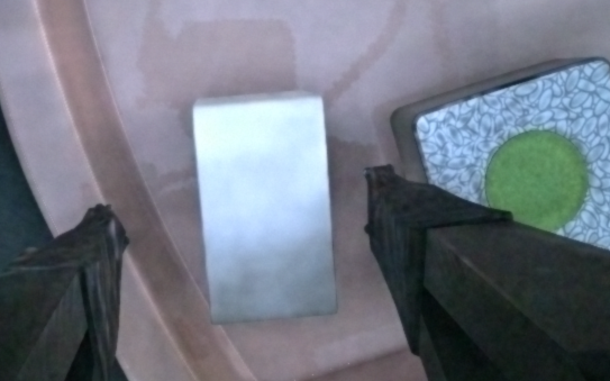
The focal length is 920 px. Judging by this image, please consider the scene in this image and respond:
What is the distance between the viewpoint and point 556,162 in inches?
6.60

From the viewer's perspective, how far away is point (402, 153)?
0.182m

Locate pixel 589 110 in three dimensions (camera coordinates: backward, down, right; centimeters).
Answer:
(-16.8, -1.4, 5.1)

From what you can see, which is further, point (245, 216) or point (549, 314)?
point (245, 216)

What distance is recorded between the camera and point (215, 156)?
0.146 metres

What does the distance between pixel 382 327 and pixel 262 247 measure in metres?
0.052

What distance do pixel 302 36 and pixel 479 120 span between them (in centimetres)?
4.0

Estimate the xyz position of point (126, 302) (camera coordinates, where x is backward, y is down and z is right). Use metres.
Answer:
(-0.176, 0.022, -0.035)

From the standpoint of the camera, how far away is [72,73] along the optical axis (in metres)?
0.173

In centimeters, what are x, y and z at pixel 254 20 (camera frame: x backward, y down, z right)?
(-18.1, -3.3, -1.0)

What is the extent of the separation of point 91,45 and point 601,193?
10.0 cm

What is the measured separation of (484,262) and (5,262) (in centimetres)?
11.4

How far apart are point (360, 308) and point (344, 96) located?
4.4 centimetres

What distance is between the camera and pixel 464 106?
165 millimetres

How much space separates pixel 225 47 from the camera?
0.181 meters

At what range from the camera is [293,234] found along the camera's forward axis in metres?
0.149

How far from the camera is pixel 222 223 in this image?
0.148 m

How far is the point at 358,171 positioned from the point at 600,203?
0.046 m

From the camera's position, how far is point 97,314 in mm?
124
